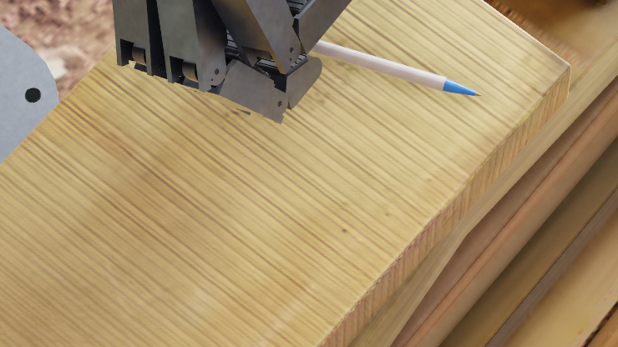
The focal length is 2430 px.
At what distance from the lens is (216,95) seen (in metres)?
1.170

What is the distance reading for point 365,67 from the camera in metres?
1.235

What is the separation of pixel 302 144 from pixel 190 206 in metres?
0.066

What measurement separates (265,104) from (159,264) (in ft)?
0.332

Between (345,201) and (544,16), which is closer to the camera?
(345,201)

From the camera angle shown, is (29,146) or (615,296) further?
(615,296)

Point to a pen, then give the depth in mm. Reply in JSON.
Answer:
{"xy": [379, 65], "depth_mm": 1232}

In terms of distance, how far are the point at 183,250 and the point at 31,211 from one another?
3.21 inches

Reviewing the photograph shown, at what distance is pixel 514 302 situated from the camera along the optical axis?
1.423 meters

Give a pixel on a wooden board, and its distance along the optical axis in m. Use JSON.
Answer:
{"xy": [500, 310], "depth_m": 1.421}

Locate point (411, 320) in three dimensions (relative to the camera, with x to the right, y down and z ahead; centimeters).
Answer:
(5.6, 8.0, 132.5)

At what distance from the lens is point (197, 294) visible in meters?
1.216

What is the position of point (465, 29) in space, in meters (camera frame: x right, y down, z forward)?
(0.081, -0.075, 1.266)

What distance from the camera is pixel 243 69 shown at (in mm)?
1172

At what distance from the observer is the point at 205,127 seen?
1.251 m

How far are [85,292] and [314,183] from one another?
0.128 m

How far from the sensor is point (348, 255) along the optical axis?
1220 millimetres

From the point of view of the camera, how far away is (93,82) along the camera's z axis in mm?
1264
